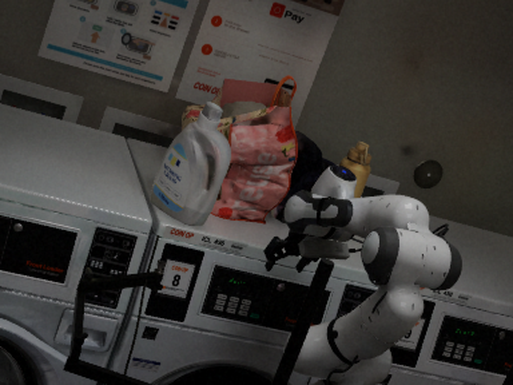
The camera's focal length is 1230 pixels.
The white laundry detergent jug at (197, 150) is at a depth of 10 feet.
The estimated length of the white laundry detergent jug at (197, 150) is 1 foot.
